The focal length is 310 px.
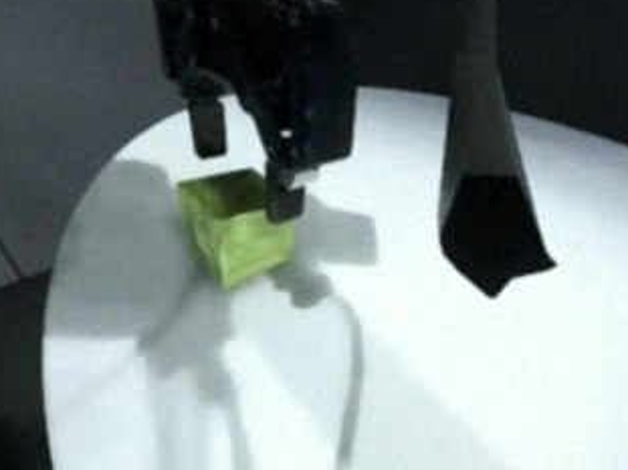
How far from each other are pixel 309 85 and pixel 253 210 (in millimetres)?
95

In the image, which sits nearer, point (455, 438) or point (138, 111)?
point (455, 438)

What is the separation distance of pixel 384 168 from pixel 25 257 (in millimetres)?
1239

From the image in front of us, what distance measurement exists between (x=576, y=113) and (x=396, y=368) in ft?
3.236

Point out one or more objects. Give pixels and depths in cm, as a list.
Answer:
- yellow-green cube (239, 220): 19.3 cm

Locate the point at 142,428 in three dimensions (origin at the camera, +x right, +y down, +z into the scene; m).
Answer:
(-0.074, 0.087, 0.146)

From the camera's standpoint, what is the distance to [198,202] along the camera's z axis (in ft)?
0.644

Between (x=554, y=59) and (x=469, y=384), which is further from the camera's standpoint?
(x=554, y=59)

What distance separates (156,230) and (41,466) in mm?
837

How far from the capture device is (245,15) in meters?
0.136

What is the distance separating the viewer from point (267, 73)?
5.99 inches

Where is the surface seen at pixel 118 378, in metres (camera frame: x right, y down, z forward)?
(-0.094, 0.072, 0.164)

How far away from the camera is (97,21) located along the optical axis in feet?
3.152

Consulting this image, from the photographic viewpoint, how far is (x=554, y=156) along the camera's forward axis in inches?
20.43

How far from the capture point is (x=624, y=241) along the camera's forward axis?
1.033 ft

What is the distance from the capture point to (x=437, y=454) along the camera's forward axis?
0.465 ft

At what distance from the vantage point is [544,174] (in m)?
0.445

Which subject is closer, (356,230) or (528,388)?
(528,388)
